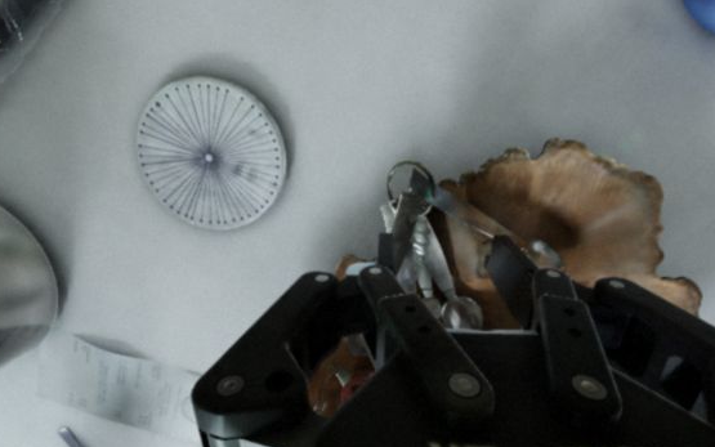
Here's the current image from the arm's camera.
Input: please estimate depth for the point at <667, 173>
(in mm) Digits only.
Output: 225
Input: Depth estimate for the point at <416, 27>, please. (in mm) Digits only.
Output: 221
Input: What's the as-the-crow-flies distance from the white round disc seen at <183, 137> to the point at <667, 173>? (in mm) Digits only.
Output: 329
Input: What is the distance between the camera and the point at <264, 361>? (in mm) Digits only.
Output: 81
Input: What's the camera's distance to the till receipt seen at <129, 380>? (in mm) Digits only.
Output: 312
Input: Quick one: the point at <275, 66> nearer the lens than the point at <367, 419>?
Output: No
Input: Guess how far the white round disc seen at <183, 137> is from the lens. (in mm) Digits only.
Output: 245
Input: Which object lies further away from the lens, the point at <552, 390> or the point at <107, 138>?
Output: point at <107, 138>
